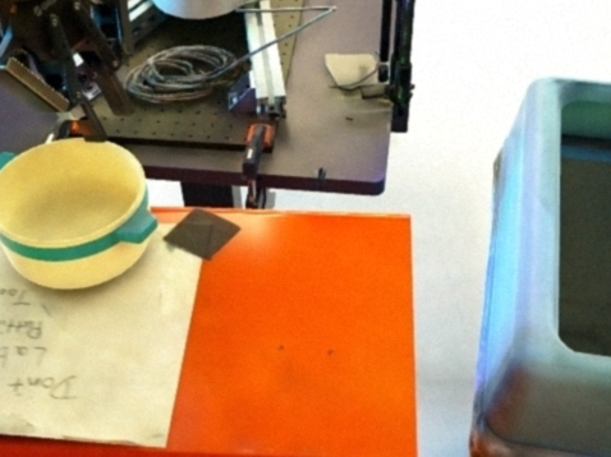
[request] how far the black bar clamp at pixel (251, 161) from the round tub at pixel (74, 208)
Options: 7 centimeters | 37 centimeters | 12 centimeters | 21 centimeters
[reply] 37 centimeters
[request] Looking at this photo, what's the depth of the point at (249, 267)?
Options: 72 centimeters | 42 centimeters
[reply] 72 centimeters
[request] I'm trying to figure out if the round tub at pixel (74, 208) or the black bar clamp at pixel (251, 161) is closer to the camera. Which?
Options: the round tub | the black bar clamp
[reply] the round tub
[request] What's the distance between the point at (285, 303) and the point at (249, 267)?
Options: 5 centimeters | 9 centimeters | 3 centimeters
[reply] 5 centimeters
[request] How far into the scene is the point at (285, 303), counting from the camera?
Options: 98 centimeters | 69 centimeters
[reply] 69 centimeters
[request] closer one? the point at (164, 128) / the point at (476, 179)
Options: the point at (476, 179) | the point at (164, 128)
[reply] the point at (164, 128)
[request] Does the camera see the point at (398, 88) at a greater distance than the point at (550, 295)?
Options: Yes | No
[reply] Yes
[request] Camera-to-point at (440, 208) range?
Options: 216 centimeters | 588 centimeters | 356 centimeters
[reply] 216 centimeters
